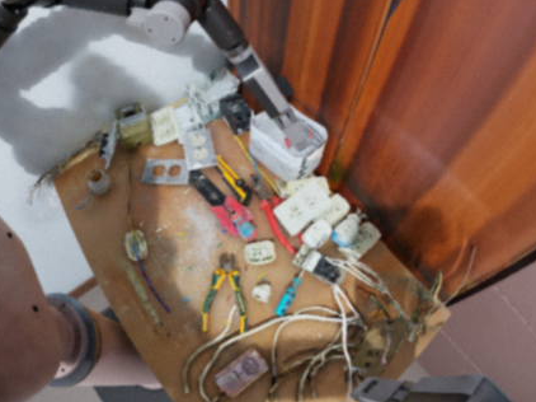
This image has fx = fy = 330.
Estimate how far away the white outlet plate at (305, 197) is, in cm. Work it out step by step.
Real span ≈ 11.3 cm
Edge pixels: (282, 223), (323, 191)
Span in pixels = √((323 - 282)² + (223 - 191)²) = 52 px
Distance = focal length × real span / span in pixels = 330 × 11.3 / 52 = 71.7 cm
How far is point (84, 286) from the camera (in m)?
1.218
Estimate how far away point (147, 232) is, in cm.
65.8
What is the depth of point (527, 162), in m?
0.368
